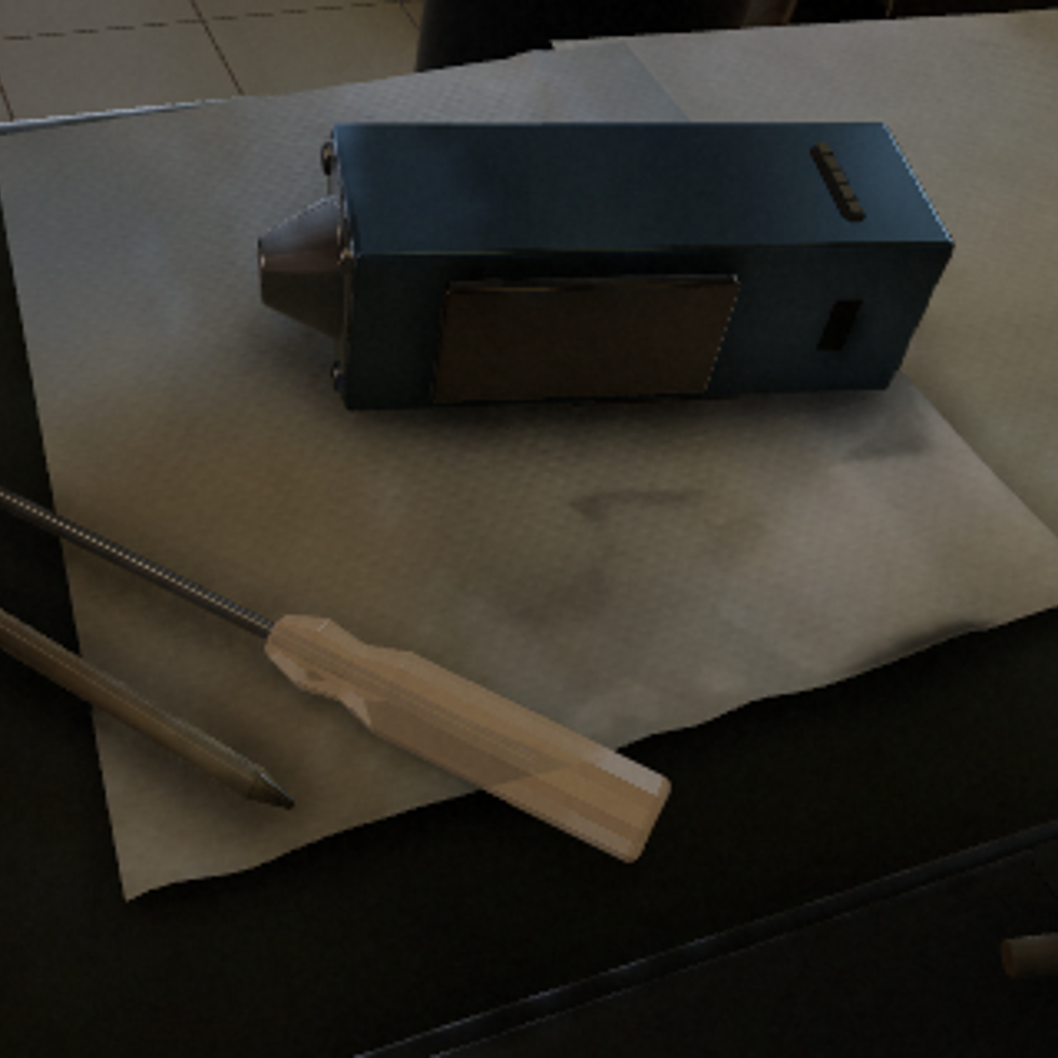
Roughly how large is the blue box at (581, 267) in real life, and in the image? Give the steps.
Real span ≈ 14.0 cm
Opposite edges: (258, 267), (945, 267)
Span in the image = 945 − 258 = 687 px
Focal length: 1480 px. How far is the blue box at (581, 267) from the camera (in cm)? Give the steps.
Distance = focal length × real span ÷ span in the image = 1480 × 14.0 ÷ 687 = 30.2 cm
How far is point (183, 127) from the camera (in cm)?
36.6
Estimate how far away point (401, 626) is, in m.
0.276
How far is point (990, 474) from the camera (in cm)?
31.8
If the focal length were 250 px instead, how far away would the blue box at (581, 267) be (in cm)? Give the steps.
Distance = focal length × real span ÷ span in the image = 250 × 14.0 ÷ 687 = 5.1 cm
